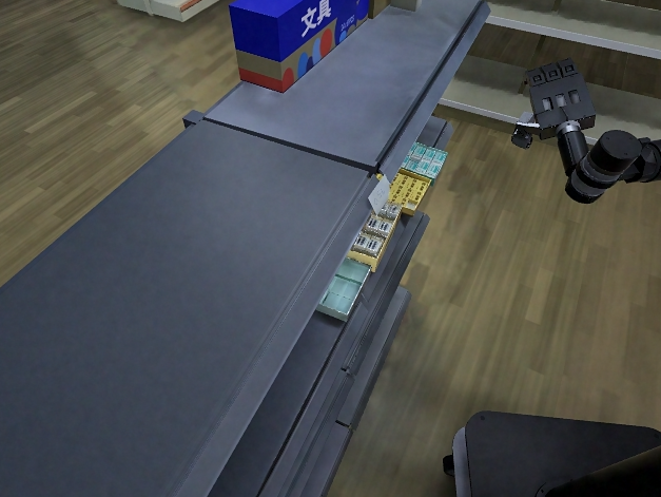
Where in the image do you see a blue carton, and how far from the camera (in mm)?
(273, 22), 633 mm

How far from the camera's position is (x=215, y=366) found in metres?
0.40

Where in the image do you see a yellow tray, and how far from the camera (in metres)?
(366, 260), 0.853 metres

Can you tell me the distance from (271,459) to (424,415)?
1102 millimetres

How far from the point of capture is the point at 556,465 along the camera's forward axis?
1112 mm

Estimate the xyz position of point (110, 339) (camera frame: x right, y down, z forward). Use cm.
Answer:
(-22.7, 9.4, 41.9)

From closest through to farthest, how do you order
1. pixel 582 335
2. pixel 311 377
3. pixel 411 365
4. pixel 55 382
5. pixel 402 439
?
pixel 55 382
pixel 311 377
pixel 402 439
pixel 411 365
pixel 582 335

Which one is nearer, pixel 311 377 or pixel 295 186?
pixel 295 186

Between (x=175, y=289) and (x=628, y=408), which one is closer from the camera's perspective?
(x=175, y=289)

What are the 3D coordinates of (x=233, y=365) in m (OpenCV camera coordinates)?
(-0.096, 0.116, 0.404)

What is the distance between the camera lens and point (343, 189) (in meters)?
0.57

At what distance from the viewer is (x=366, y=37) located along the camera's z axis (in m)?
0.86

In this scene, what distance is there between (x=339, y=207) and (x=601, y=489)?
80.2 cm

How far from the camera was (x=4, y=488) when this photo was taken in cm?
33.1

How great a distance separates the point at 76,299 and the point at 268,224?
23.1cm

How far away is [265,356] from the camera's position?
0.41m

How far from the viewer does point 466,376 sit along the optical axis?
1.69m

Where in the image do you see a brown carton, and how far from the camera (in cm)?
(378, 0), 90.1 cm

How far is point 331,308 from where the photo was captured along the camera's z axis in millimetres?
783

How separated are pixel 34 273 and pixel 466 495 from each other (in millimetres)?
1241
